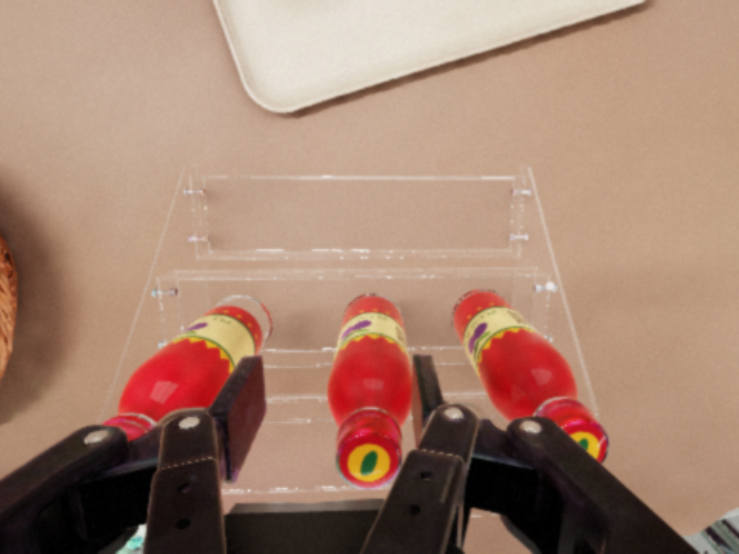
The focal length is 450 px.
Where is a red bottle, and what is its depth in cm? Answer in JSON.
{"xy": [485, 325], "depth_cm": 29.1}
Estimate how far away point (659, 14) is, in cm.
40.2
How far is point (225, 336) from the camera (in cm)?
27.9
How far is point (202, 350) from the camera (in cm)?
25.1
